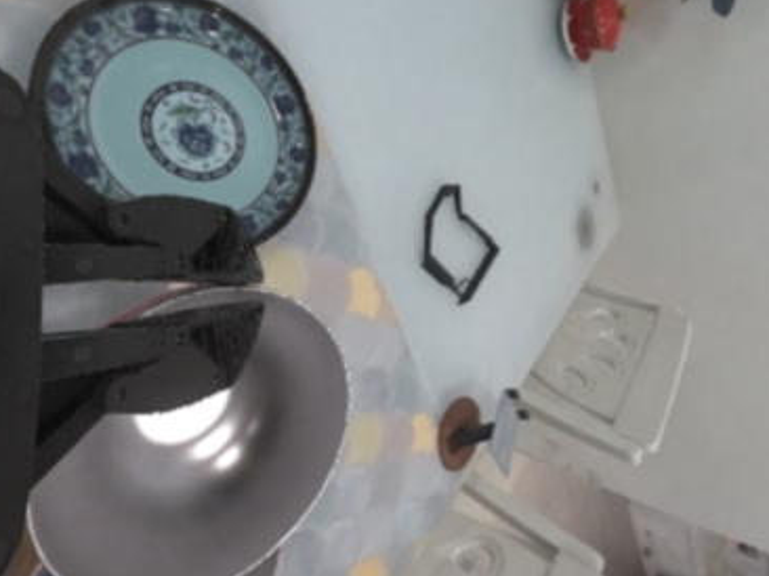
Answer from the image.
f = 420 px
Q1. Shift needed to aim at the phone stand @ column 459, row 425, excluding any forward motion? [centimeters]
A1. right: 9.4 cm and down: 18.6 cm

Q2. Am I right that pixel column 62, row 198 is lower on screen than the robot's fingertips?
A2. no

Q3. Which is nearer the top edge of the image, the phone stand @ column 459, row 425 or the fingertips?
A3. the fingertips

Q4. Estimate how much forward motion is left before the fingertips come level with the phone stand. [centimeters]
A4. 37.4 cm

